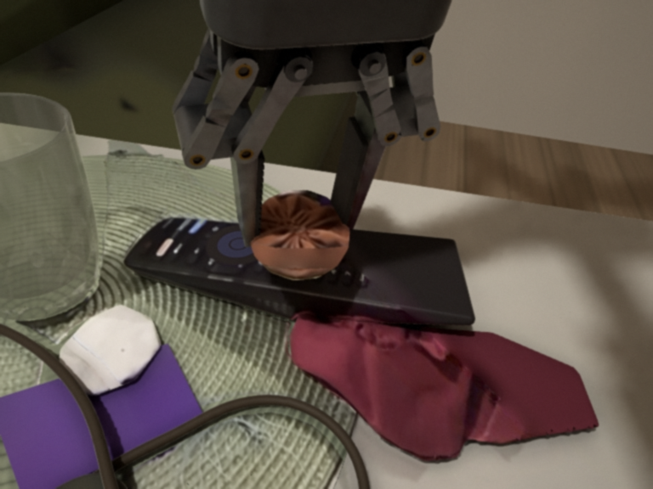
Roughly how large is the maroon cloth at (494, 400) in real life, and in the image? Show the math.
Physical size ≈ 14.8 cm
Edges: (317, 381), (594, 411)
Size in pixels = √((594 - 317)² + (411 - 381)²) = 279 px
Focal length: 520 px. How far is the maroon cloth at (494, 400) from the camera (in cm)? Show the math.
Depth = focal length × physical size / size in pixels = 520 × 14.8 / 279 = 27.6 cm
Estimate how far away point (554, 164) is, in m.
2.04
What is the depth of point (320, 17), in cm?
16.5
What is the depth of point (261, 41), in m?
0.17
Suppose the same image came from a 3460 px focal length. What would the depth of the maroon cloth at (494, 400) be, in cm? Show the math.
Depth = focal length × physical size / size in pixels = 3460 × 14.8 / 279 = 183.5 cm
